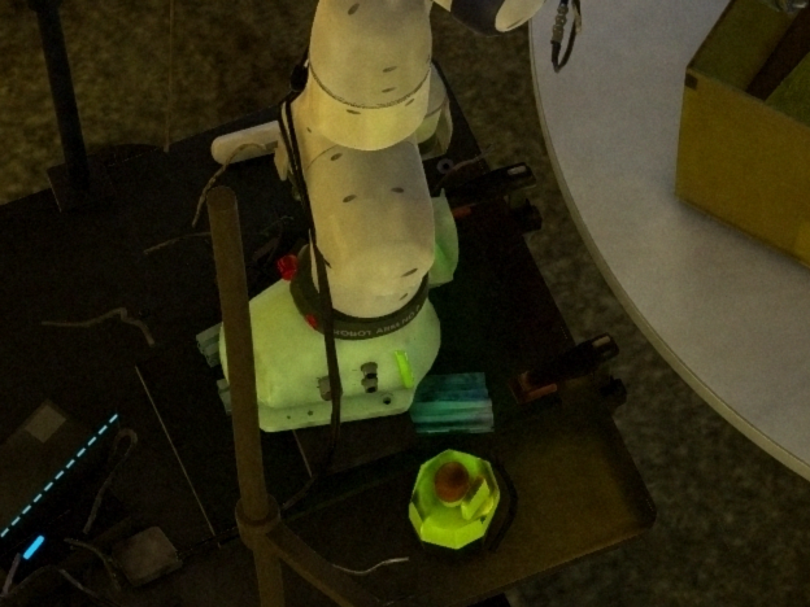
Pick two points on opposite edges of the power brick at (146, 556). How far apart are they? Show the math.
Actual size ≈ 4.9 cm
Opposite edges: (136, 534), (156, 578)
Size in the image = √((156 − 136)² + (578 − 534)²) = 48 px
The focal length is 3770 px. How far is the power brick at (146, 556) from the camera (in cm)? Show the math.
Distance = focal length × actual size ÷ size in the image = 3770 × 4.9 ÷ 48 = 384.9 cm
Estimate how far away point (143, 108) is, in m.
4.885
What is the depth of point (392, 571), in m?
3.775
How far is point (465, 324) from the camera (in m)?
3.889
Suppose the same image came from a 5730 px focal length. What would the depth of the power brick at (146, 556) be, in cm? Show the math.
Distance = focal length × actual size ÷ size in the image = 5730 × 4.9 ÷ 48 = 584.9 cm
